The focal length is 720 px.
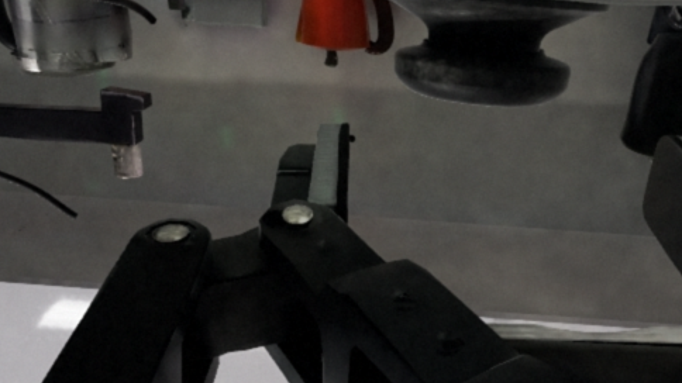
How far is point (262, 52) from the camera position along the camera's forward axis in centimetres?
108.7

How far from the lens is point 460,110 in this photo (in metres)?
1.080

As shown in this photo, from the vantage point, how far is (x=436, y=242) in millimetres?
1035

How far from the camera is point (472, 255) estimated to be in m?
0.990

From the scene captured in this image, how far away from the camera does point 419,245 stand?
102.0cm

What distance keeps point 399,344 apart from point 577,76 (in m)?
1.041

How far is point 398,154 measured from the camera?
1.110 metres

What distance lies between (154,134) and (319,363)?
42.29 inches

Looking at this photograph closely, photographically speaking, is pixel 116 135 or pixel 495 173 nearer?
pixel 116 135

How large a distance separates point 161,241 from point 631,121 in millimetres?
883

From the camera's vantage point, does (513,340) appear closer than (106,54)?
Yes

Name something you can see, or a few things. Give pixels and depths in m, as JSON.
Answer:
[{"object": "grey coffee package", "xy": [245, 3], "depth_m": 1.018}, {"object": "red moka pot", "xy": [343, 3], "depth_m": 0.912}]

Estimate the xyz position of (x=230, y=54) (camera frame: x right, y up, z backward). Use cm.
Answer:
(-16.6, 20.7, -109.3)

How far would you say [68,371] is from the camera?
8.3 cm

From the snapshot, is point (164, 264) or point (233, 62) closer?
point (164, 264)

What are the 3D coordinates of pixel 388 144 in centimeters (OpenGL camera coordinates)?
(7.3, 7.3, -110.7)

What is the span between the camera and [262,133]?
3.684 ft

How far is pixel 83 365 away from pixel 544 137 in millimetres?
1055
